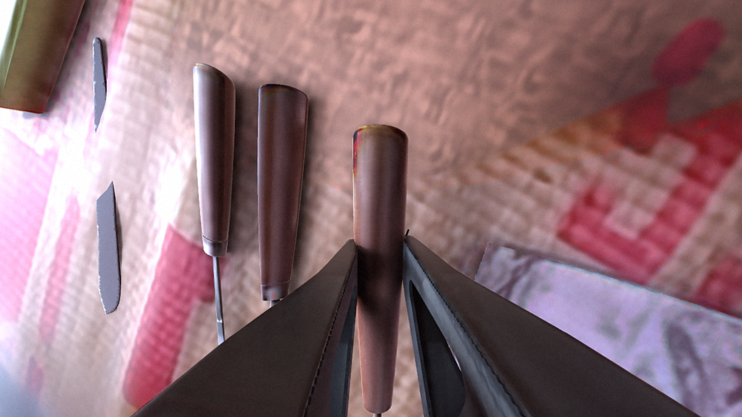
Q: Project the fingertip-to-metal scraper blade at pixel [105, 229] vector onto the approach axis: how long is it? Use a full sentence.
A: The along-axis distance from the fingertips to the metal scraper blade at pixel [105, 229] works out to 60mm.
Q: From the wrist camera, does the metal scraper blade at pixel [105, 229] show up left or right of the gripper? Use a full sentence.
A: The side of the gripper that the metal scraper blade at pixel [105, 229] is on is the left.
